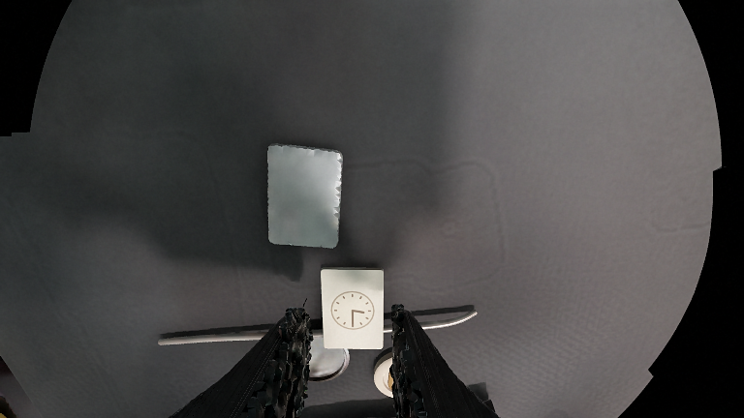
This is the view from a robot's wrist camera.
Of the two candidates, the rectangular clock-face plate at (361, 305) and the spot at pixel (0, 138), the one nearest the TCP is the rectangular clock-face plate at (361, 305).
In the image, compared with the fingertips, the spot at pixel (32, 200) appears higher.
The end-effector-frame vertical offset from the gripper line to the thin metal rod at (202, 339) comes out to 2 cm down.
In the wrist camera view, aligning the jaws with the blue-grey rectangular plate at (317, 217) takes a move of 1 cm to the left and 2 cm up.
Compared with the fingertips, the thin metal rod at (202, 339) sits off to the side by 5 cm to the left.
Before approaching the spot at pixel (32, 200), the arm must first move 9 cm to the left and 3 cm up.
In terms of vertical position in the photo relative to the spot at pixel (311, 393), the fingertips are further up.
